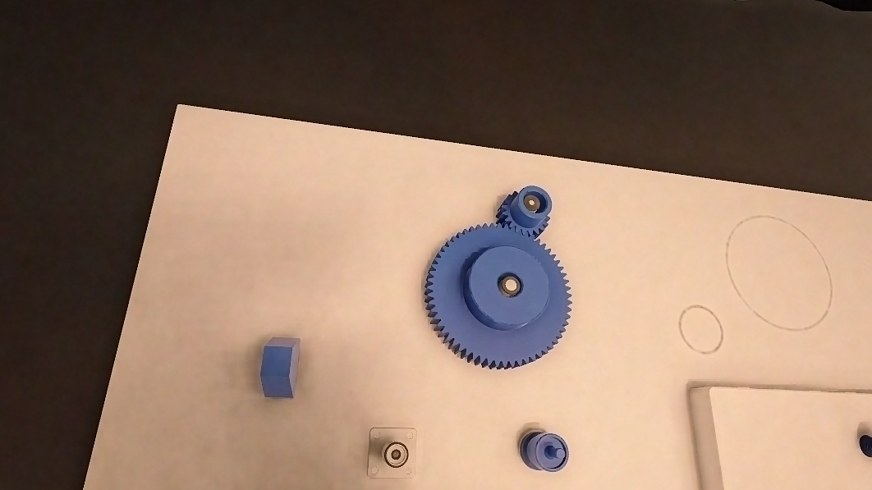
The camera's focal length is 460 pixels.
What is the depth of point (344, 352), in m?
0.180
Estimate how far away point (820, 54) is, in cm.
30.2
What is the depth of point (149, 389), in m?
0.163
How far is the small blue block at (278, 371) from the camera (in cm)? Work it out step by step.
Actual span ≈ 2.1 cm
Opposite edges: (275, 398), (282, 337)
Apparent span = √((282 - 275)² + (398 - 337)²) = 61 px
Distance from the camera = focal length × actual span / apparent span = 460 × 2.1 / 61 = 15.8 cm
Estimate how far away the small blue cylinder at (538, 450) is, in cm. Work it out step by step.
Actual span ≈ 1.9 cm
Opposite edges: (519, 448), (568, 454)
Apparent span = √((568 - 519)² + (454 - 448)²) = 49 px
Distance from the camera = focal length × actual span / apparent span = 460 × 1.9 / 49 = 17.8 cm
